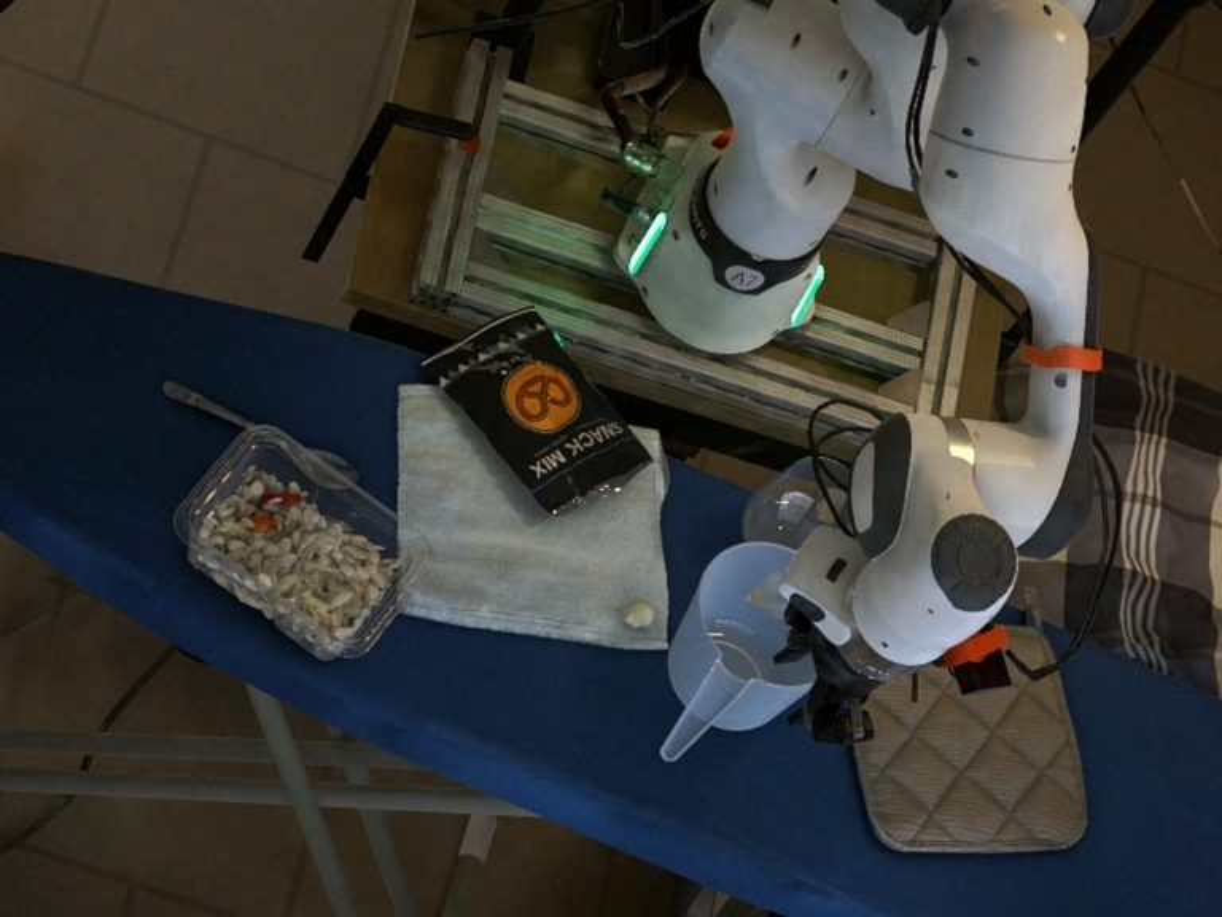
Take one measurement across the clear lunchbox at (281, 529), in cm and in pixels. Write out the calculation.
True size ≈ 18.8 cm
Endpoints: (207, 473), (396, 615)
Size in the image = sqrt((396 - 207)^2 + (615 - 473)^2) = 236 px
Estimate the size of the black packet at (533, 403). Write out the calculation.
True size ≈ 18.3 cm
Endpoints: (474, 329), (607, 496)
Size in the image = sqrt((607 - 474)^2 + (496 - 329)^2) = 213 px
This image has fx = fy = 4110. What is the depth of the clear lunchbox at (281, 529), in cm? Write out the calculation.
Depth = focal length * true size / size in the image = 4110 * 18.8 / 236 = 327.4 cm
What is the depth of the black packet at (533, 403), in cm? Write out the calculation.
Depth = focal length * true size / size in the image = 4110 * 18.3 / 213 = 353.1 cm
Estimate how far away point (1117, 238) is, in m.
4.951
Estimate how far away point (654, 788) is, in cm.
334.7
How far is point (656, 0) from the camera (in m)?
3.818
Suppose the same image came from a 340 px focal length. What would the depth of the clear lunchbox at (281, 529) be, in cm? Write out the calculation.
Depth = focal length * true size / size in the image = 340 * 18.8 / 236 = 27.1 cm
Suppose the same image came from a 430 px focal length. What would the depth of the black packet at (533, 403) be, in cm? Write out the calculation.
Depth = focal length * true size / size in the image = 430 * 18.3 / 213 = 36.9 cm
